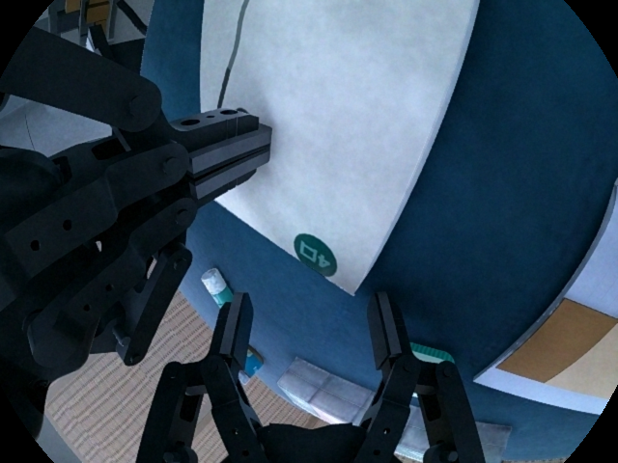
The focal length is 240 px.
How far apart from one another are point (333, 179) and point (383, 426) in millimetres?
91

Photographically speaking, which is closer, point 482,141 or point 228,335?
point 482,141

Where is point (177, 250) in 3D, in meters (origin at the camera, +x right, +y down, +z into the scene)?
(-0.043, 0.006, 0.070)

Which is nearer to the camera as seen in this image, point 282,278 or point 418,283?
point 418,283

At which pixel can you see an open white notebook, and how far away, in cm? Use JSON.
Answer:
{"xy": [572, 289], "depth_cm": 5.1}

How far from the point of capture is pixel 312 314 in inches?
7.49

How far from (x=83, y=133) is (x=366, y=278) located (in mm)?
439

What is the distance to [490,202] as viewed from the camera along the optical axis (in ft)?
0.227

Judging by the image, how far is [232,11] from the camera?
0.062 meters

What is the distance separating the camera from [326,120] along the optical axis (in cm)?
7.0

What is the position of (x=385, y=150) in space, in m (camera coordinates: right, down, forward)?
(0.023, -0.024, 0.065)

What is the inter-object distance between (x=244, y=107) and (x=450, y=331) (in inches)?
6.05

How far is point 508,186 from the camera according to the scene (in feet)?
0.203

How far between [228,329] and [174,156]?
80 mm

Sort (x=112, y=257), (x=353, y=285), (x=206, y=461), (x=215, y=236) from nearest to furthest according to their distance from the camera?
1. (x=112, y=257)
2. (x=353, y=285)
3. (x=215, y=236)
4. (x=206, y=461)

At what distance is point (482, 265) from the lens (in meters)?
0.082

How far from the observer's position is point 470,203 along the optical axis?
7.5 cm

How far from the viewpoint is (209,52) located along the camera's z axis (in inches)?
3.16
